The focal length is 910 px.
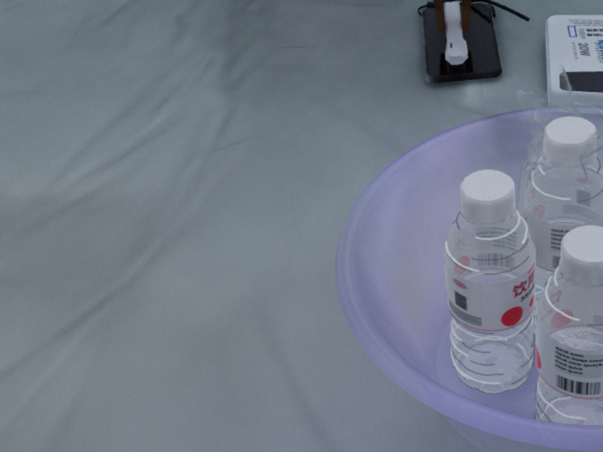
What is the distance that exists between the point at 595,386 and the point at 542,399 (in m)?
0.05

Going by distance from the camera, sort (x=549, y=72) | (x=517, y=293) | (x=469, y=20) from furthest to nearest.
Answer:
(x=469, y=20)
(x=549, y=72)
(x=517, y=293)

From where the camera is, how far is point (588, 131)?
1.932 ft

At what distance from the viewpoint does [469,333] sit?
62.4 cm

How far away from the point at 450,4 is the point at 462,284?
1.757ft

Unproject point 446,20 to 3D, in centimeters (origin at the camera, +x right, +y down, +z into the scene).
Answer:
(16.1, -22.9, 101.2)

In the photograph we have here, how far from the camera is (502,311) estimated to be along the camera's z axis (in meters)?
0.60

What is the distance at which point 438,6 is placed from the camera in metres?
0.98

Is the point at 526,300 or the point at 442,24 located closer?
the point at 526,300

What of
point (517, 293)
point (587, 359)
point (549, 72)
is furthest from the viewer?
point (549, 72)

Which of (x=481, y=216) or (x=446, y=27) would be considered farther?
(x=446, y=27)

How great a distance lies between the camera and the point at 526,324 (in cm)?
62.2

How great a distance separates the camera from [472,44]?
100.9 centimetres

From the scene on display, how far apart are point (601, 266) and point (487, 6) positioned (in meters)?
0.63

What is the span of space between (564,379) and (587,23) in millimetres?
541

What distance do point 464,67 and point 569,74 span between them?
0.387 ft

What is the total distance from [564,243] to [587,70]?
445 mm

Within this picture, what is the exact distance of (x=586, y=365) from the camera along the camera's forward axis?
536 millimetres

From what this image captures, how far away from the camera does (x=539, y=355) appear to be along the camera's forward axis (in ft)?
1.86

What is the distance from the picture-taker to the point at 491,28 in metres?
1.03

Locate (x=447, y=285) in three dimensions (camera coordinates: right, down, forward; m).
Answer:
(0.098, 0.040, 0.616)

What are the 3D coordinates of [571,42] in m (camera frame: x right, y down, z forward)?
(0.281, -0.191, 0.948)

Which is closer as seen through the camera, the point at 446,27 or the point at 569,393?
the point at 569,393
